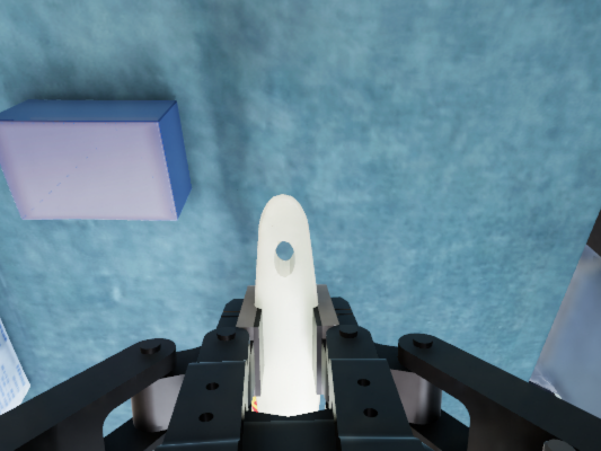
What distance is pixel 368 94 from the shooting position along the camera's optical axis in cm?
23.5

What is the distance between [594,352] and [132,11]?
21.43 inches

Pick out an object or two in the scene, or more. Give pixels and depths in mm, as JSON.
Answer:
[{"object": "rectangular box", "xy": [37, 141], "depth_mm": 201}]

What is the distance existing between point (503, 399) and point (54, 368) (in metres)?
0.358

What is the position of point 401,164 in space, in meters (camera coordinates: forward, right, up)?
(0.257, 0.062, 0.038)

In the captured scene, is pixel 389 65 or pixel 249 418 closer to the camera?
pixel 249 418

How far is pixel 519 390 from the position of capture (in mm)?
87

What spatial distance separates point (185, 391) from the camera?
0.257 feet

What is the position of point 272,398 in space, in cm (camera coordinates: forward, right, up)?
(14.5, -1.0, -6.0)

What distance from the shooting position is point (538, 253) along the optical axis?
294 millimetres

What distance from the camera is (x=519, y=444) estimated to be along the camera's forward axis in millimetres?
80

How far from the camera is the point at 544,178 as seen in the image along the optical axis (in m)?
0.265

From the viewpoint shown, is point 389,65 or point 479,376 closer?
point 479,376

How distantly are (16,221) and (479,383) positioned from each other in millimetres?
287

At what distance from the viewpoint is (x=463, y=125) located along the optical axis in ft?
0.805

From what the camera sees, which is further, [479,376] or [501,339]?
[501,339]

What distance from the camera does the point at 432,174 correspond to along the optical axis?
0.261 meters

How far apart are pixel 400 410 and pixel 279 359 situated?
0.229 feet
